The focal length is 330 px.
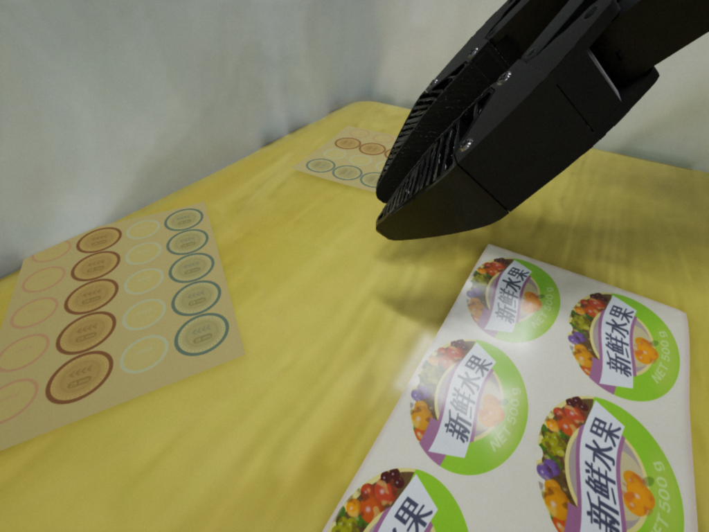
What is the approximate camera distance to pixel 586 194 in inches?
10.92

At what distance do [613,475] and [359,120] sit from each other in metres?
0.386

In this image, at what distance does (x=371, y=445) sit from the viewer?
13.7 centimetres

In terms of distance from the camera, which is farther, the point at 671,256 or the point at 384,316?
the point at 671,256

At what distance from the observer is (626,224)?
0.814 ft

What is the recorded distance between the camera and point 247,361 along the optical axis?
0.165m

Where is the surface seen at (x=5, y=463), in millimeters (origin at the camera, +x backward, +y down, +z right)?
(-132, 80, -141)

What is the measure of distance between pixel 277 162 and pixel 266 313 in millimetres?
186

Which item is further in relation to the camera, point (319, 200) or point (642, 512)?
point (319, 200)

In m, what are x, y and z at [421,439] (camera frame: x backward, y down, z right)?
(-0.138, 0.073, 0.028)

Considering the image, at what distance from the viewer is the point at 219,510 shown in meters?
0.121

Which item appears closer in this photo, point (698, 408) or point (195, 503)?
point (195, 503)

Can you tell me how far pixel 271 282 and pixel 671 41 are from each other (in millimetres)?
191

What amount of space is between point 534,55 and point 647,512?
0.162 meters

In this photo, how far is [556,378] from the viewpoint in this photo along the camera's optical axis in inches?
6.19

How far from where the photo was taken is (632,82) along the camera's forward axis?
9.0 centimetres

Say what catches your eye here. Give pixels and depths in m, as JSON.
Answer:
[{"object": "beige sticker sheet", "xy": [120, 341], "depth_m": 0.171}]

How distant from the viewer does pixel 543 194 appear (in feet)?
0.913
